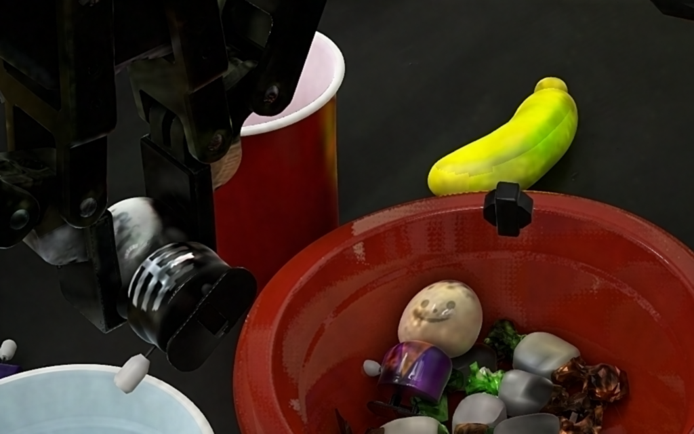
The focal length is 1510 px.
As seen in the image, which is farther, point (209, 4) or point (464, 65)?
point (464, 65)

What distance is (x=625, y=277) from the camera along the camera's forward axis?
0.558m

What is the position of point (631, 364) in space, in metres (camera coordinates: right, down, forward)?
(0.105, 0.054, 0.554)

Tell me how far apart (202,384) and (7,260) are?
0.128m

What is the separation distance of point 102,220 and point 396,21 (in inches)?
17.54

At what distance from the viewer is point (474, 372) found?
0.561 metres

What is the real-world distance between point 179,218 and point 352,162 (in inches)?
12.22

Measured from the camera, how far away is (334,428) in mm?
538

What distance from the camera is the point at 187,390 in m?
0.590

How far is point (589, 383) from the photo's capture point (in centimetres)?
55.2

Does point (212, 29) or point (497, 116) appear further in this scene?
point (497, 116)

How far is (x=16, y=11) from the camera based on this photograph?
31.7 cm

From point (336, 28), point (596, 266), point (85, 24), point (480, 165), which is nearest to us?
point (85, 24)

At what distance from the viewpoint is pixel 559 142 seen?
0.658 meters

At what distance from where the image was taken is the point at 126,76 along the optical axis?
776mm

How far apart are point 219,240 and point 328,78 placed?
0.078 meters

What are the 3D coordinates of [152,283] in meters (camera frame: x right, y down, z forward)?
(-0.048, 0.016, 0.371)

